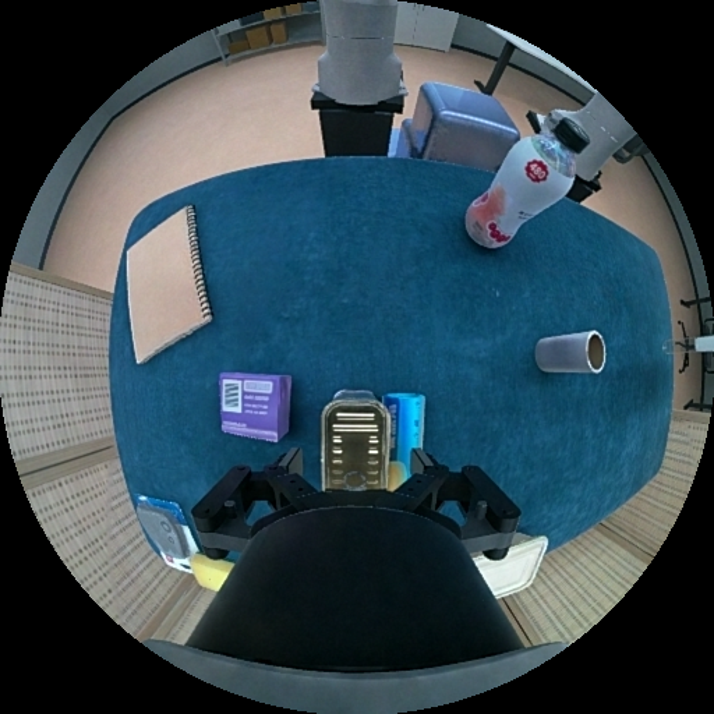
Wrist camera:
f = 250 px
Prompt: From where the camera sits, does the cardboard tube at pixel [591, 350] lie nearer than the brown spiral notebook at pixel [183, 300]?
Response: Yes.

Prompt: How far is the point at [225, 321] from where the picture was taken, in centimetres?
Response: 27.9 centimetres.

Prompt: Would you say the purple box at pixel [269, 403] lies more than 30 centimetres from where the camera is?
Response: No.

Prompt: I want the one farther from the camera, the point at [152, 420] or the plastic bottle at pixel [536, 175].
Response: The point at [152, 420].

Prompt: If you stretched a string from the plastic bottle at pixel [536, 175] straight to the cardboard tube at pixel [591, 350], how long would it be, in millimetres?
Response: 214 millimetres.

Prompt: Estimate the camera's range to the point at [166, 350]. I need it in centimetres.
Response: 27.7 centimetres.

